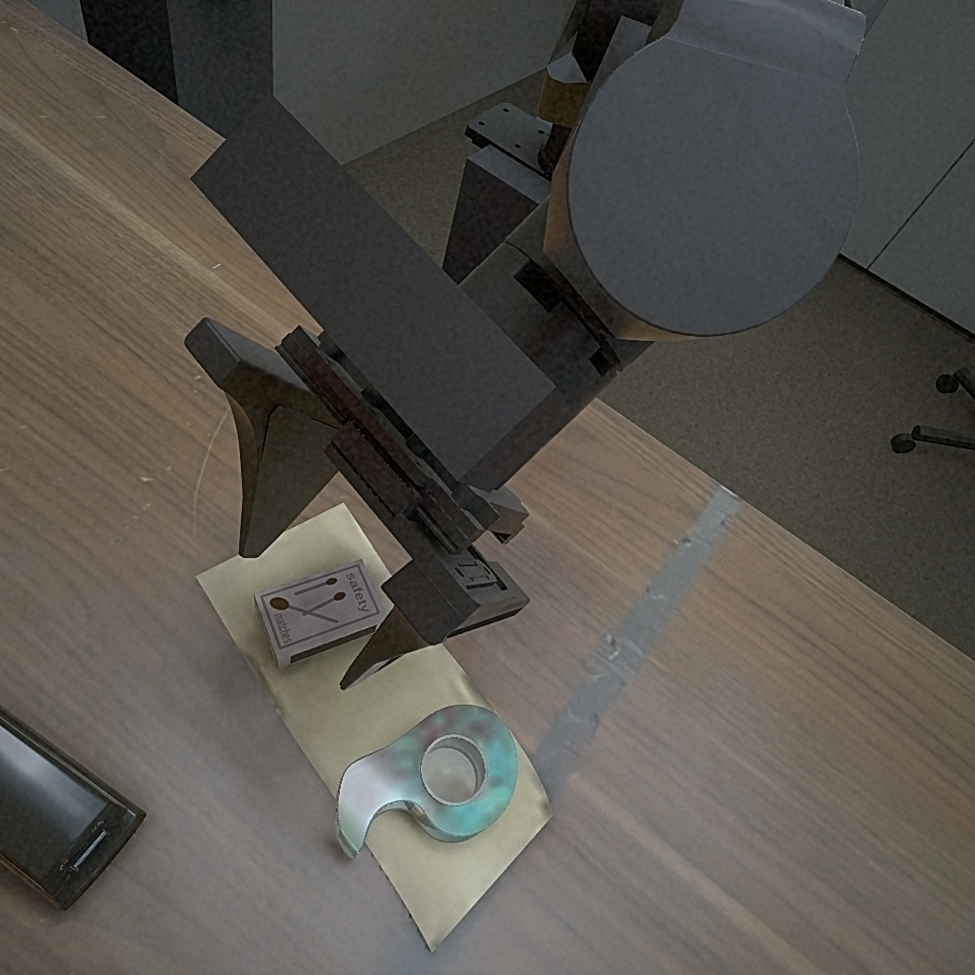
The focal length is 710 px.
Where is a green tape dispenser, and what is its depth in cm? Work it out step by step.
Pixel: (473, 783)
Edge pixels: (340, 844), (513, 737)
Size in the image = √((513 - 340)² + (844 - 737)²) = 203 px
Actual size ≈ 8.3 cm
Distance from the camera = focal length × actual size / size in the image = 710 × 8.3 / 203 = 29.0 cm
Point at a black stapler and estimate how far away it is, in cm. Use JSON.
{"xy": [96, 821], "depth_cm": 25.0}
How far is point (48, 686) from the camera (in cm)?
30.3
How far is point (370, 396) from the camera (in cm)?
19.8
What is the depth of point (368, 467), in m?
0.188
